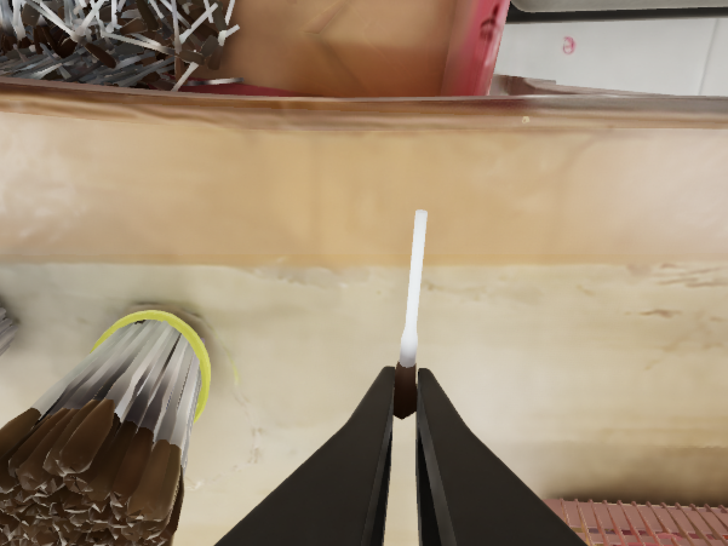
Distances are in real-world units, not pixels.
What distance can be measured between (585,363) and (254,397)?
0.441 feet

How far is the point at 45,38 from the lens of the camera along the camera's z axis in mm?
259

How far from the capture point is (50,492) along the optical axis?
0.12 m

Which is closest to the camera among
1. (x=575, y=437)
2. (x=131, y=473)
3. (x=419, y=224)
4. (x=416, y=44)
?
(x=419, y=224)

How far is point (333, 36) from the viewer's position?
0.823 ft

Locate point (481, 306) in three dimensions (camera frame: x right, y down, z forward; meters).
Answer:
(0.044, 0.012, 0.140)

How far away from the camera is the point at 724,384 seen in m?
0.14

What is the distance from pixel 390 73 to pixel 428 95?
0.03 metres

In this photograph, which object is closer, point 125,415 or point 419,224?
point 419,224

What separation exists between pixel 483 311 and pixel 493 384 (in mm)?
35

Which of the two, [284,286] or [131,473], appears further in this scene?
[284,286]

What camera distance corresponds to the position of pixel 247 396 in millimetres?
173

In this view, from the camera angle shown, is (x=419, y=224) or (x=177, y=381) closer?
(x=419, y=224)

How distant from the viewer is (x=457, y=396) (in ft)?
0.53

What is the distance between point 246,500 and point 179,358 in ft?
0.32

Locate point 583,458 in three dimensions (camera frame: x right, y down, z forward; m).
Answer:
(0.098, 0.081, 0.170)

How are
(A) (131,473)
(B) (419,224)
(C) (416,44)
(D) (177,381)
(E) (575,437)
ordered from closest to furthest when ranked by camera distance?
(B) (419,224), (A) (131,473), (D) (177,381), (E) (575,437), (C) (416,44)

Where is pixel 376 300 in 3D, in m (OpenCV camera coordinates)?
(0.005, 0.010, 0.144)

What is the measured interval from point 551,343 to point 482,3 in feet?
0.61

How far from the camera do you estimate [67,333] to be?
0.17 metres

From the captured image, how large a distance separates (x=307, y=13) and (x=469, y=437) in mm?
269

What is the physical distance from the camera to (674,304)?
130mm

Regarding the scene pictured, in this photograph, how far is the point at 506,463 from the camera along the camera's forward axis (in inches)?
6.92
